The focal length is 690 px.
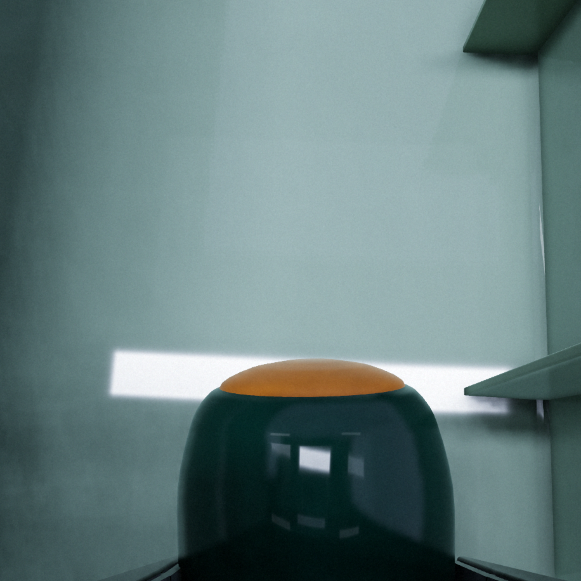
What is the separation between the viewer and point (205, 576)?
0.251 feet

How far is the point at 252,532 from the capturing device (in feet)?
0.235

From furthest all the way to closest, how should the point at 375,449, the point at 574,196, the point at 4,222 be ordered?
the point at 4,222, the point at 574,196, the point at 375,449

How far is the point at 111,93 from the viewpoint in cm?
21.3

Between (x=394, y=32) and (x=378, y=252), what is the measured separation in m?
0.073

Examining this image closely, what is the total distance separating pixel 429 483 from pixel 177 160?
0.152 metres

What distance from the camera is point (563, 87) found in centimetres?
19.4

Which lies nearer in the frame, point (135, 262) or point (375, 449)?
point (375, 449)

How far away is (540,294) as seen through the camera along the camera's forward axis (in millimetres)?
196

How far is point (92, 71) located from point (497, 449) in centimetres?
16.4

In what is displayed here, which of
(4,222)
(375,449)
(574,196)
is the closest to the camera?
(375,449)

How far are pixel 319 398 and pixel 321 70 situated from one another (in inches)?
6.33

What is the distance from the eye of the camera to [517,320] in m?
0.196

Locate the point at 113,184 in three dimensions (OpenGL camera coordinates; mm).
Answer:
(-53, 31, -206)

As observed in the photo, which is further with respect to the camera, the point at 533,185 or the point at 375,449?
the point at 533,185

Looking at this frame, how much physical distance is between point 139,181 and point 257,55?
0.179ft

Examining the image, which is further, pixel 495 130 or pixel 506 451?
pixel 495 130

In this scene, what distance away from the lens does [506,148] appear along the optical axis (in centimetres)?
20.8

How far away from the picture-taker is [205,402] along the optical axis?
83 mm

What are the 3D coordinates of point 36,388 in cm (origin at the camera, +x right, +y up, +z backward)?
(-7.0, -2.7, -19.2)

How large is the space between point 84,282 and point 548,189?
13.6 centimetres

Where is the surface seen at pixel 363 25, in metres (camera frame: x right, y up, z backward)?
(0.023, 0.083, -0.218)

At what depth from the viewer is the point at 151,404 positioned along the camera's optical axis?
0.191 m
